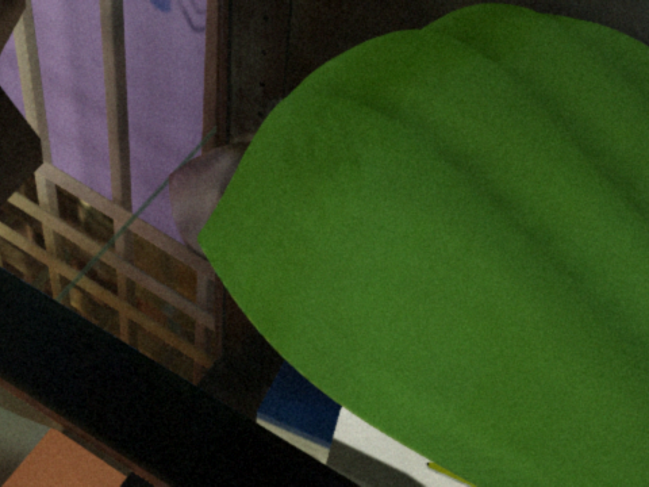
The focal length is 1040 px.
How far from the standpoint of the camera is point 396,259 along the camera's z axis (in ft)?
0.633

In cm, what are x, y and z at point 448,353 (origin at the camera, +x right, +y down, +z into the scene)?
(2.3, 2.0, 19.0)

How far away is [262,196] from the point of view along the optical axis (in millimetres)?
209

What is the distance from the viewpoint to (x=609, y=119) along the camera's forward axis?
0.703 ft

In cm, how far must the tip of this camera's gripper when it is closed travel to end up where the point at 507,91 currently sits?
9.9

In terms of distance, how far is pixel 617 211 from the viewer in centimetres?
19.5

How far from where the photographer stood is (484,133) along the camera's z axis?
211 millimetres

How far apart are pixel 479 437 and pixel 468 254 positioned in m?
0.033

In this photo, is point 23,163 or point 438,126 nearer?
point 23,163

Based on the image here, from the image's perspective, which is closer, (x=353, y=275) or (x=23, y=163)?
(x=23, y=163)

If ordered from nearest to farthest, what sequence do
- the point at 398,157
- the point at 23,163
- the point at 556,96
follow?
the point at 23,163 < the point at 398,157 < the point at 556,96

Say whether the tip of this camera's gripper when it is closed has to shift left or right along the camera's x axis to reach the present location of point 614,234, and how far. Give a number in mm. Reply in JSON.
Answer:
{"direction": "right", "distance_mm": 41}

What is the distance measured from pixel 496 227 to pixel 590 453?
0.144 feet

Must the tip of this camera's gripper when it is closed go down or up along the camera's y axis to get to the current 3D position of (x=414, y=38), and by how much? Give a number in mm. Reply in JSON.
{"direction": "up", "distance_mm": 24}

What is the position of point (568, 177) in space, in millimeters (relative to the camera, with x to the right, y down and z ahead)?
(47, -13, 200)

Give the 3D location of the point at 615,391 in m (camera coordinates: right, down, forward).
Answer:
(0.050, 0.026, 0.178)

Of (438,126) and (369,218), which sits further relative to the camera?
(438,126)

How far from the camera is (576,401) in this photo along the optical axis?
0.180m

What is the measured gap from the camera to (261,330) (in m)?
0.209

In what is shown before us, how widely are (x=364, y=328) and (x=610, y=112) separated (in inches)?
2.76

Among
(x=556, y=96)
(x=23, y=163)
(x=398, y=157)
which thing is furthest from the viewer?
(x=556, y=96)

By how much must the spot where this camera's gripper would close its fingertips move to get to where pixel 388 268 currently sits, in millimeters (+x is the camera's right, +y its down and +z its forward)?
(-1, 27, 75)

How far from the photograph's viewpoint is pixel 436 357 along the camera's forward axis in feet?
0.626

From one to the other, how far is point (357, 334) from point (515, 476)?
1.53 inches

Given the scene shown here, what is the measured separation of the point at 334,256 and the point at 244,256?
0.070 feet

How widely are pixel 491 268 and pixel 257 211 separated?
50 mm

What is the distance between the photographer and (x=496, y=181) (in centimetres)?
20.8
